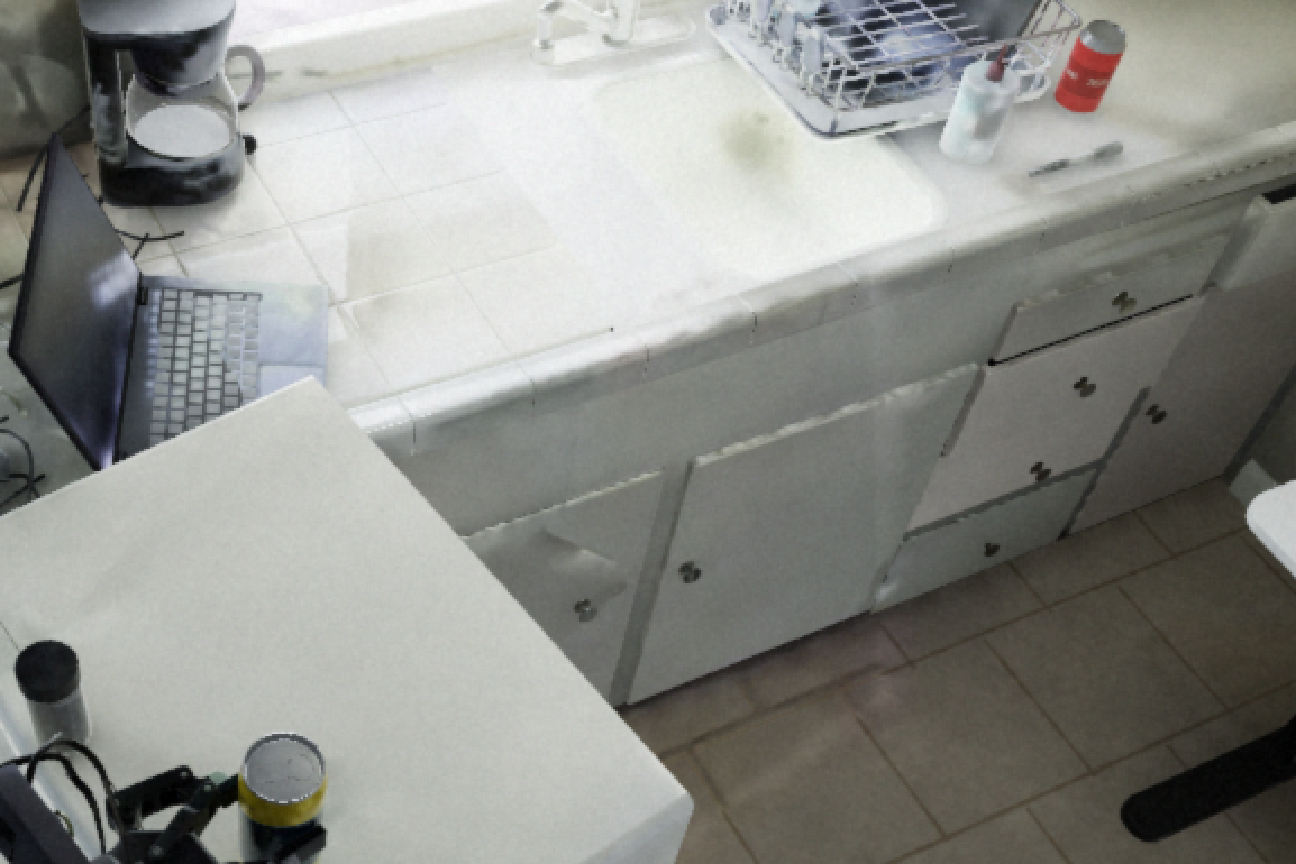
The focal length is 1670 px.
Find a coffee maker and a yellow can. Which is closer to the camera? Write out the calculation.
Coffee maker: pixel (142, 21), depth: about 187.7 cm
Yellow can: pixel (286, 793), depth: about 104.8 cm
Comparison: 104.8 < 187.7
Closer: yellow can
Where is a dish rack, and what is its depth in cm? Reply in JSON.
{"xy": [872, 34], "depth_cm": 240.4}
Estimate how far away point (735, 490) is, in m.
2.328
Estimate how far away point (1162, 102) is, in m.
2.390
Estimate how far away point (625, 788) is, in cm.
124.7
